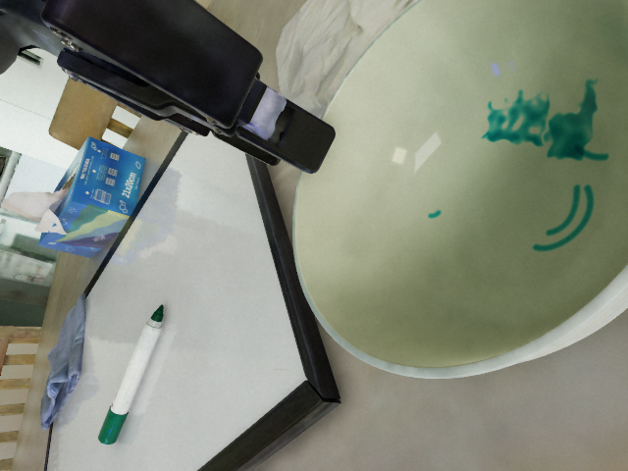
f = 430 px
Operator: how far is the spot at pixel <525, 341> from the spot at pixel <371, 69> in real life
In cm, please.
Robot: 13.5 cm
Operator: How far away does the blue-grey towel at <67, 350> sit from the point where this was shot (cm)?
Robot: 68.2 cm
Operator: How far into the scene is the white marker at <120, 400>, counting from the camera (cm)?
Robot: 43.9 cm
Operator: The white marker at <120, 400> to the white tissue at <43, 207>, how far (cm)?
Robot: 44.0 cm
Operator: The spot at pixel <285, 340> vs the blue tissue box at <116, 181>: is the first one nearer the camera? True or false?
Robot: true
Operator: Camera distance of the white tissue at <43, 207> (cm)?
Robot: 72.4 cm
Operator: Give me the depth of the spot at pixel <371, 69>. In cm, please.
Robot: 20.2 cm
